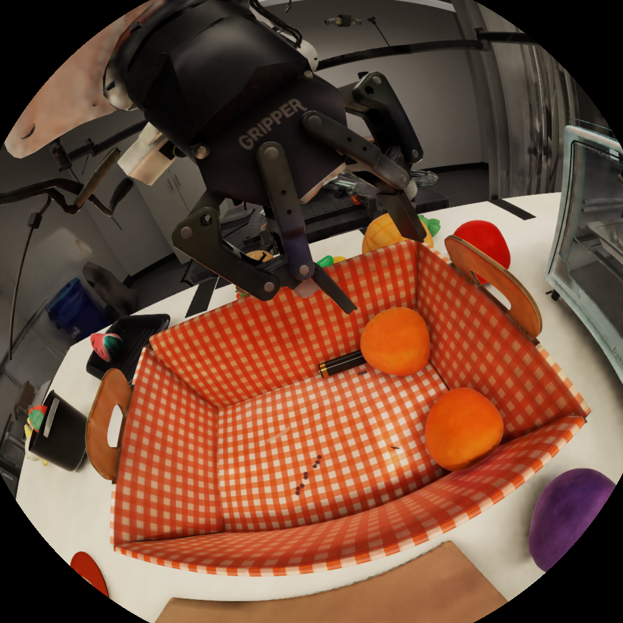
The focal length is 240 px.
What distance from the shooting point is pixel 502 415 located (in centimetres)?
10.7

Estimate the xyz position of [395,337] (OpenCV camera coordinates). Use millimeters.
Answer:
(61, 19, 167)

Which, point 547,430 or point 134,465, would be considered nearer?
point 547,430

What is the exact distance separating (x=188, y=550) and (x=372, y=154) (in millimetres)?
224

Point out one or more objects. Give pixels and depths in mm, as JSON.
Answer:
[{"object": "black pot", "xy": [62, 421], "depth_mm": 183}, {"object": "orange fruit", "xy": [393, 330], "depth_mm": 169}, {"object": "watermelon slice", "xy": [113, 347], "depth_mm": 317}, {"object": "small battery", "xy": [325, 367], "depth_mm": 209}]

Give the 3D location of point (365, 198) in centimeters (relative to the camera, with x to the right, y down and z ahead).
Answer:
(10.0, -21.0, 40.9)

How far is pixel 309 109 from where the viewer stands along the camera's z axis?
0.08 meters

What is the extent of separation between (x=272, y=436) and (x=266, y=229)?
348 mm

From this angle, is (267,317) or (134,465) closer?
(134,465)

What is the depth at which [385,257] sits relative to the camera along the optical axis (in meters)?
0.18

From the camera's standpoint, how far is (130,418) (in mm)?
131

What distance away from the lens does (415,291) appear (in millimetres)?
196

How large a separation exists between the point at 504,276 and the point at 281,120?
12.0cm

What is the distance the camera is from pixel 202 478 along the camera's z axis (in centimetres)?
15.1

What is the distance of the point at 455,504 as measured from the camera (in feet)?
0.20

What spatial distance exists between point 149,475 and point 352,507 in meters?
0.14

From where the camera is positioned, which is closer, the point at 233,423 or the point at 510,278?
the point at 510,278

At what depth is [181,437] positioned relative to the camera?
16.2 centimetres
